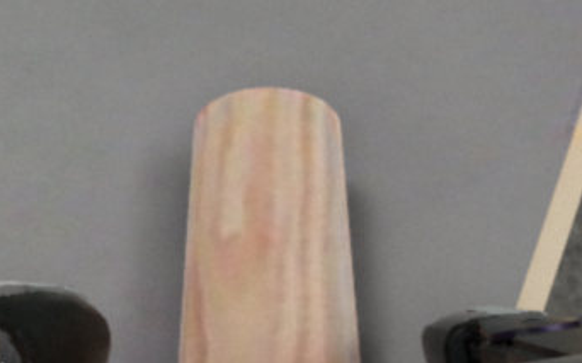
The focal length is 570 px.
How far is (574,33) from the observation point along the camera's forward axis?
0.749ft

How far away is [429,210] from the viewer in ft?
0.630

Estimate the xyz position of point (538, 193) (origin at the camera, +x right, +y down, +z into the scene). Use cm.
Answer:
(8.3, 0.4, 19.6)

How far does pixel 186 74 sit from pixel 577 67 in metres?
0.149

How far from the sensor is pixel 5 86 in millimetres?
209

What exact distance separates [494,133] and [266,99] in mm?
94

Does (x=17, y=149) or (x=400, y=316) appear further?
(x=17, y=149)

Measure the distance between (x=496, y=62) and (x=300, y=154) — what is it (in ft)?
0.364

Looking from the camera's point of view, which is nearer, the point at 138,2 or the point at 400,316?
the point at 400,316

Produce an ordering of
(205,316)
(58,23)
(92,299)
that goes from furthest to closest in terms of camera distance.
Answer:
1. (58,23)
2. (92,299)
3. (205,316)

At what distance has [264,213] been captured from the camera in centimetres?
14.0

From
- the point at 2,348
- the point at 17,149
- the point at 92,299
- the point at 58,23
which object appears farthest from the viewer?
the point at 58,23

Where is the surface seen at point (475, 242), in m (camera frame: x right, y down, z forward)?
(0.059, 0.019, 0.187)

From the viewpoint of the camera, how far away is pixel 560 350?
7.7 cm

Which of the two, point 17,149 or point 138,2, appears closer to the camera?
point 17,149

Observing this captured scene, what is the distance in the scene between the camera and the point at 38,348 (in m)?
0.100

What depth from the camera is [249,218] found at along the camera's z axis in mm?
140

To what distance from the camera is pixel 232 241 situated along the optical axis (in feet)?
0.455

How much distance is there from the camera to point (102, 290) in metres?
0.176

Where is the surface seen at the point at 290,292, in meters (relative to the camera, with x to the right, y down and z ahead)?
(0.000, 0.025, 0.132)

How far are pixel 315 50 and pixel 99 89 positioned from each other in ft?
0.273

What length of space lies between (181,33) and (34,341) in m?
0.150

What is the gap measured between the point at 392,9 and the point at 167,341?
0.501ft
